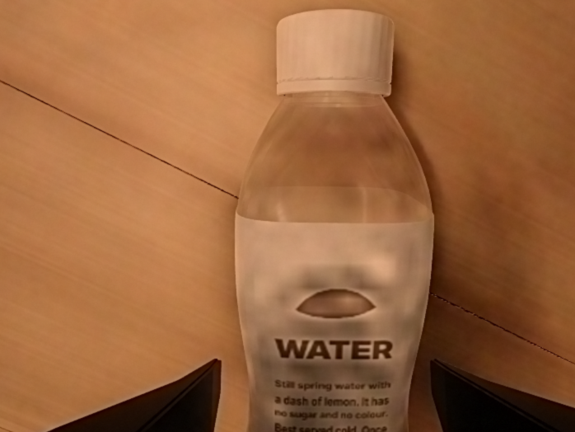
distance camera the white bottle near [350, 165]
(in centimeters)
approx. 9.8 cm
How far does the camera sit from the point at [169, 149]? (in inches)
approx. 6.0 in
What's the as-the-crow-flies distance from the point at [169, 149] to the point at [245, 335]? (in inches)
approx. 3.1 in
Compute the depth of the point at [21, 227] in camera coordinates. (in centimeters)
approx. 16.1 cm
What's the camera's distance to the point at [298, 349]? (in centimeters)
approx. 10.7 cm
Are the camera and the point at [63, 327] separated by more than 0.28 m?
nope
